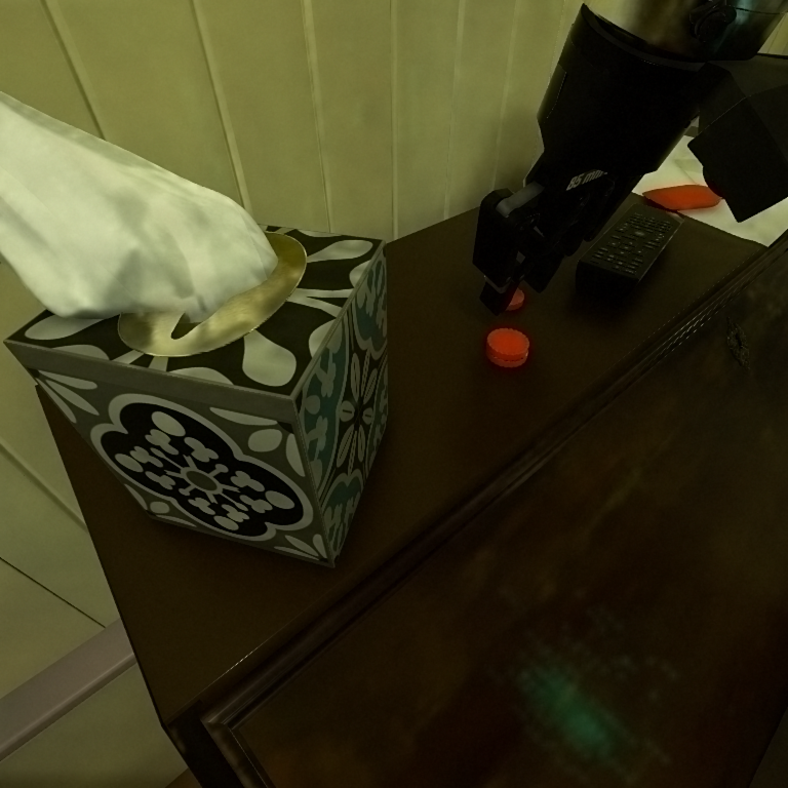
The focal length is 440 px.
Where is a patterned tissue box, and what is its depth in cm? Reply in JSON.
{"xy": [243, 426], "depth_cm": 15.4}
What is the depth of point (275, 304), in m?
0.172
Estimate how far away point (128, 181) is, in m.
0.165
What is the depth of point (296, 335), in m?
0.158
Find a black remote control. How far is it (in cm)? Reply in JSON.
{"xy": [644, 226], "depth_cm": 44.1}
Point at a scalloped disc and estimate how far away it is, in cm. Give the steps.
Location: (499, 346)
Edges: (486, 344), (529, 344)
Span in pixels = 529 - 486 = 43 px
Real span ≈ 3.2 cm
Depth = focal length × real span / span in pixels = 440 × 3.2 / 43 = 32.7 cm
